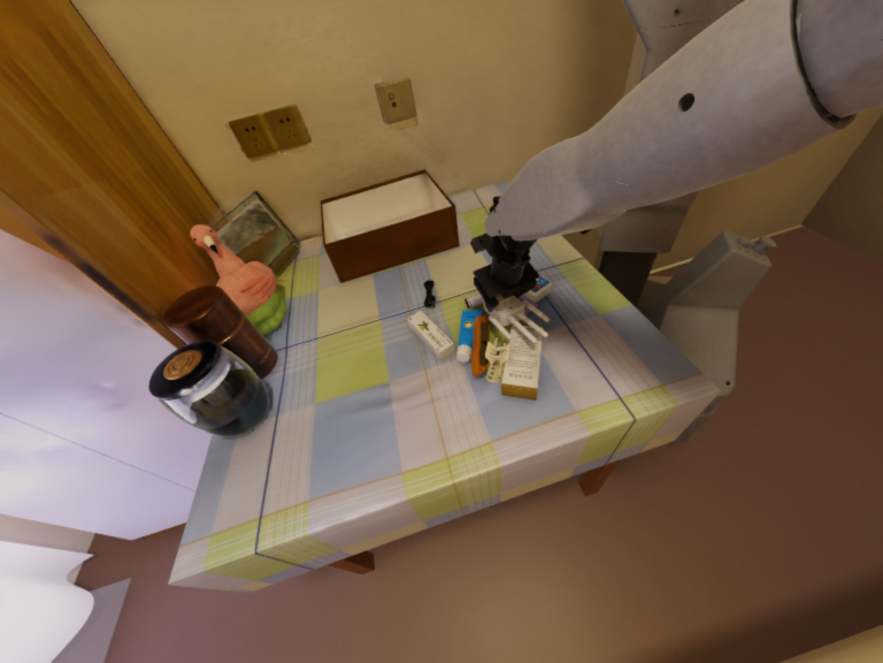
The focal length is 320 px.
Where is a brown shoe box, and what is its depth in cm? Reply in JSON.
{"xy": [390, 214], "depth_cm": 103.3}
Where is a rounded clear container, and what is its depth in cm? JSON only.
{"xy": [235, 396], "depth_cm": 53.9}
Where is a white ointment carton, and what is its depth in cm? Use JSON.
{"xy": [428, 336], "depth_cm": 65.7}
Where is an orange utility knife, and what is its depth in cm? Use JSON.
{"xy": [478, 342], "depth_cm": 62.0}
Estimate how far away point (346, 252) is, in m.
0.809
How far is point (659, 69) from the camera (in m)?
0.243
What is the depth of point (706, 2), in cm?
46.2
